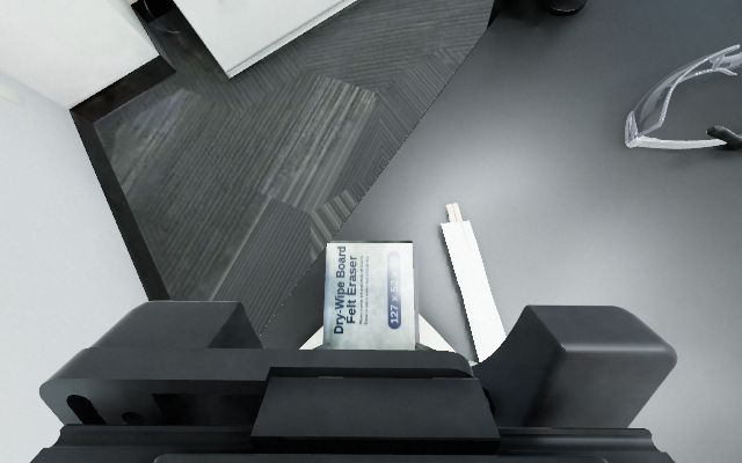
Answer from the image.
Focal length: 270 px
finger-to-clear safety glasses at (657,95) gap - 10.1 in.
the long white strip at (477,294) forward distance from tips along the gripper's axis - 1.7 in.
the long white strip at (477,294) L/R of the gripper - Right.
